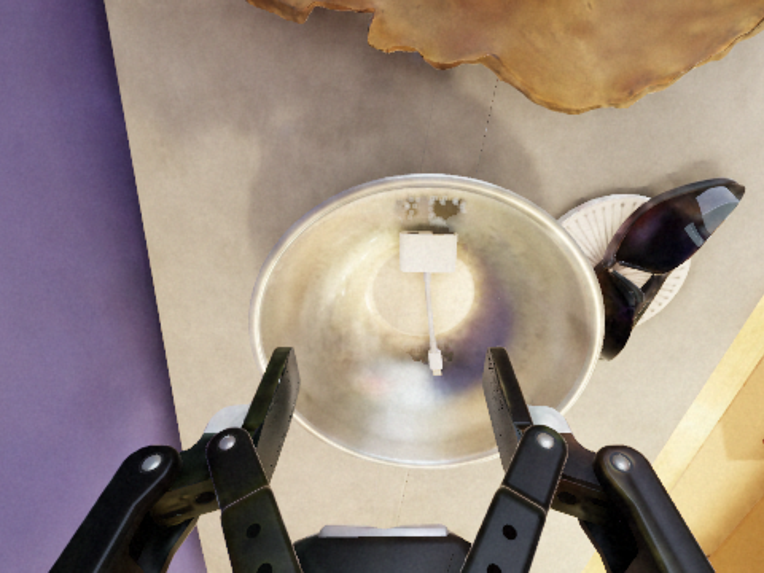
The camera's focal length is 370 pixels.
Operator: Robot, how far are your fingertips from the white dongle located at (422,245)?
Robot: Approximately 103 mm.
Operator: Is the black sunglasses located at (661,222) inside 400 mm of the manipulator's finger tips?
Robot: Yes.
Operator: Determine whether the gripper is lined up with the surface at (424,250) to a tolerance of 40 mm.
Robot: Yes.
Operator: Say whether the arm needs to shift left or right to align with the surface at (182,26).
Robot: Left.
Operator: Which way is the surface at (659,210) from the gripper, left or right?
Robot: Right.
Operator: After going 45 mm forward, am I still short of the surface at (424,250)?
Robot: Yes.
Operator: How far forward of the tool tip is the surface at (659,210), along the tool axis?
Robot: Approximately 96 mm.
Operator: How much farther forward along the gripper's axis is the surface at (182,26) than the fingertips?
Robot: Approximately 137 mm.
